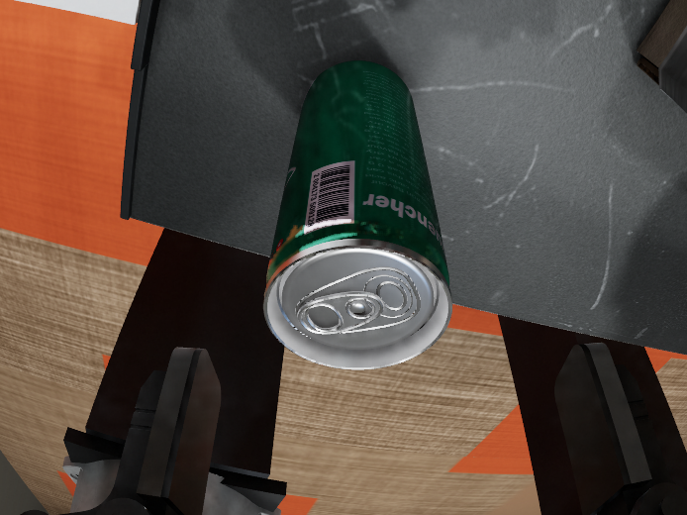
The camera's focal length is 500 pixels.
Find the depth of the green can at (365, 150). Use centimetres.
~15.0 centimetres

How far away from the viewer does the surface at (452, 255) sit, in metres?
~0.297 metres

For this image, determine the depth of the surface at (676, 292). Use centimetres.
~32.1 centimetres

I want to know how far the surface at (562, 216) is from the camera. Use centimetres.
~27.5 centimetres

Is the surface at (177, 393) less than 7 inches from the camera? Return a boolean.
true

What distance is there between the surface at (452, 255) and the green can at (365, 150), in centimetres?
~16.1 centimetres

